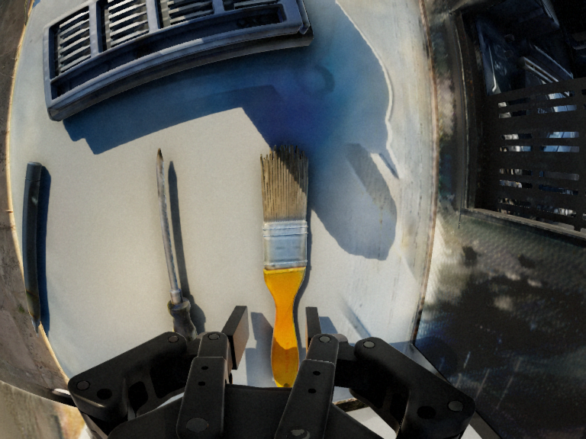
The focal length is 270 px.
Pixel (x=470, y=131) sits 134 millimetres from the camera.
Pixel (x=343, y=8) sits 145 millimetres from the camera.
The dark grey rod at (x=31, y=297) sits 126 millimetres from the camera.
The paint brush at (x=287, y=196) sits 152 millimetres from the camera.
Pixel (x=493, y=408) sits 99 millimetres from the camera.
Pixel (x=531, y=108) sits 95 millimetres from the camera.
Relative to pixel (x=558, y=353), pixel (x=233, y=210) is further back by 87 millimetres.
